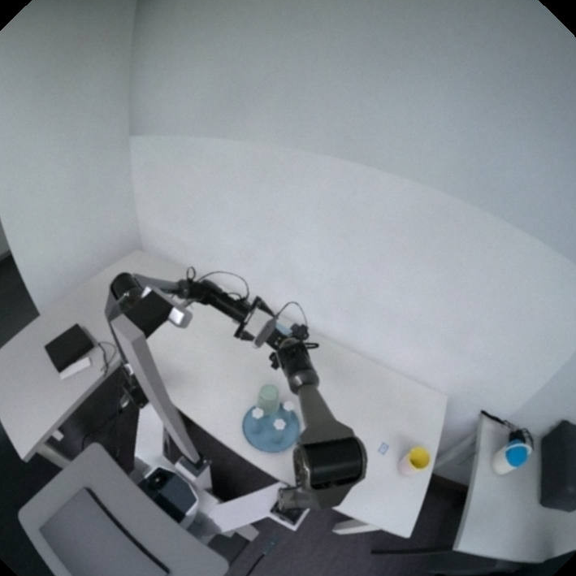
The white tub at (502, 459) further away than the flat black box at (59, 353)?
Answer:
no
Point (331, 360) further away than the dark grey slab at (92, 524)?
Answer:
yes
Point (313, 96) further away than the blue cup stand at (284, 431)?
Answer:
no
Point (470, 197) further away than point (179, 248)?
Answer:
no
